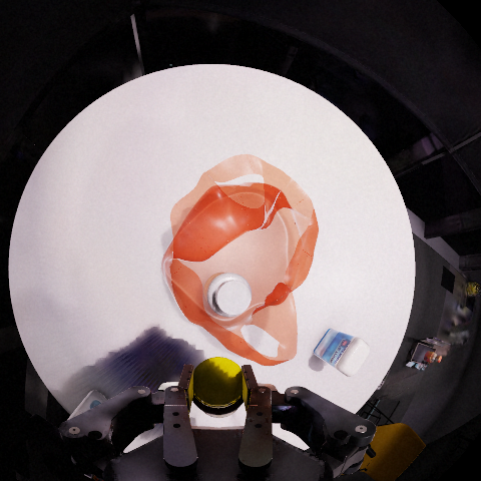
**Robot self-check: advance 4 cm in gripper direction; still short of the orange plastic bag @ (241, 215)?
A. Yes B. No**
A.

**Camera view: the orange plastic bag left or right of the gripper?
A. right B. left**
A.

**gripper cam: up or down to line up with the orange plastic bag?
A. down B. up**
B.

